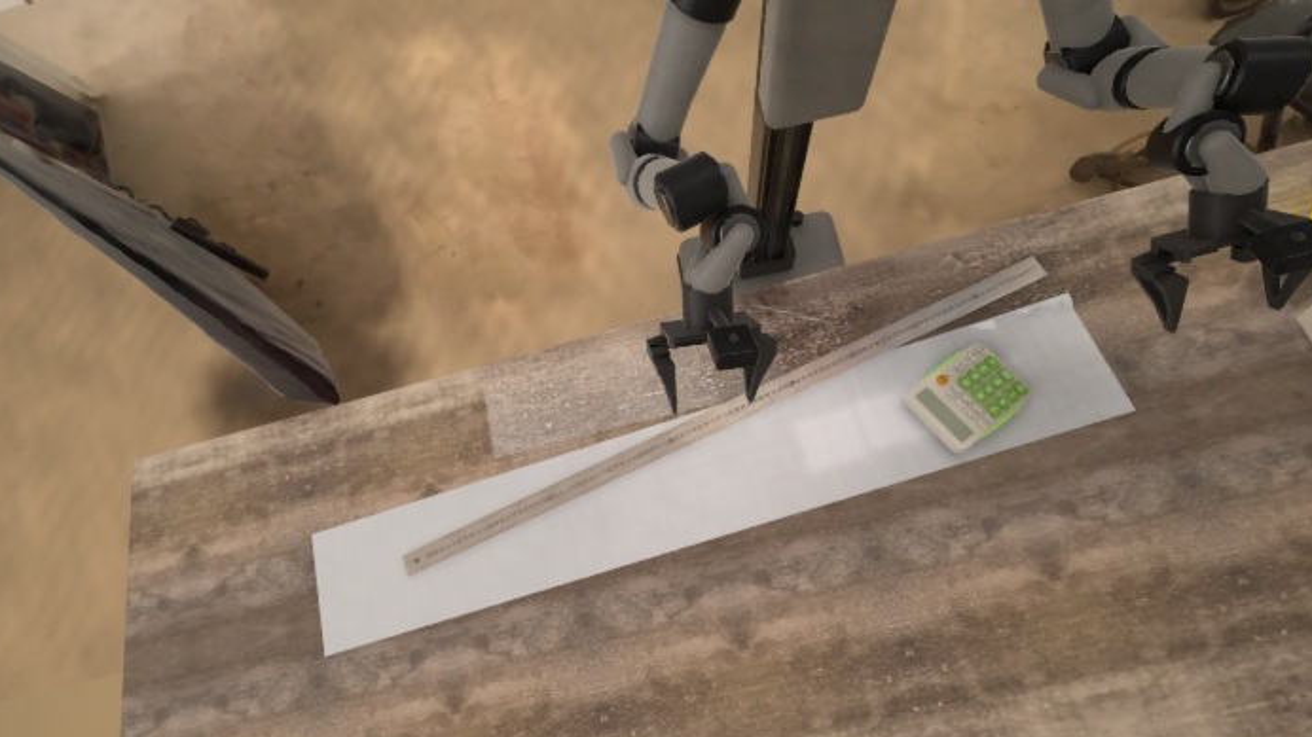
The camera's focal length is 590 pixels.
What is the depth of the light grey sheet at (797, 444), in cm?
86.3
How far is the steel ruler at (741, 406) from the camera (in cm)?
87.9
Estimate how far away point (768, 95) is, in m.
0.969
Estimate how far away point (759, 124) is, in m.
1.238
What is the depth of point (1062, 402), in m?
0.823
